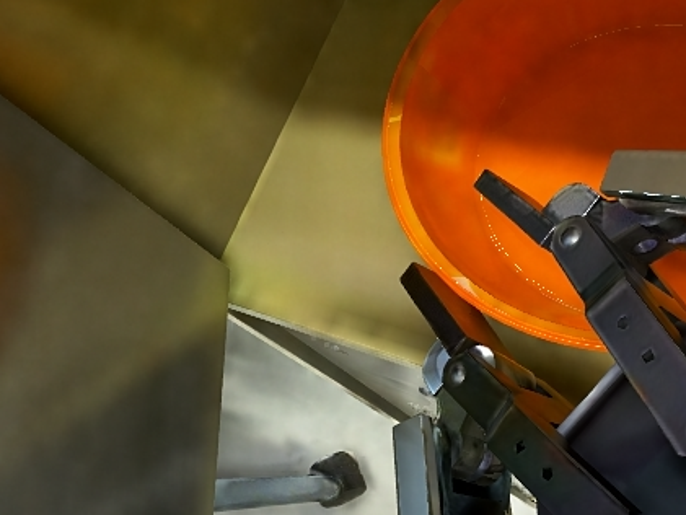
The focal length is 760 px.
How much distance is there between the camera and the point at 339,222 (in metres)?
0.297

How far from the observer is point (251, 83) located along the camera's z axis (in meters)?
0.305

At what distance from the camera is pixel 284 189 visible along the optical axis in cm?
31.5

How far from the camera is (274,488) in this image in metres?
0.972

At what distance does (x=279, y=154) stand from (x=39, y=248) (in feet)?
0.432

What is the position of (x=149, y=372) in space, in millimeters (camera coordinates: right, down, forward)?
(-61, 36, 247)

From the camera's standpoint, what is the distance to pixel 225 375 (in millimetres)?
1190

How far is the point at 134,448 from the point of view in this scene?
0.234 m

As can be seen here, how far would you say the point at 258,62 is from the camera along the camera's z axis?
1.002ft

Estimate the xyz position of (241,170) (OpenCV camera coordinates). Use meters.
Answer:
(-0.041, -0.036, 0.312)

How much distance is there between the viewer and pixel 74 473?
0.209m

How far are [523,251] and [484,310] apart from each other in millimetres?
55

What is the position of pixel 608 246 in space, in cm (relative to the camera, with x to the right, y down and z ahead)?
(5.7, -0.2, 16.2)

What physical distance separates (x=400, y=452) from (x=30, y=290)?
0.345ft

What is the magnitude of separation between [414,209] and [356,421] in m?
0.871

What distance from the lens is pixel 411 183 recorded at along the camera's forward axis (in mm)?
248
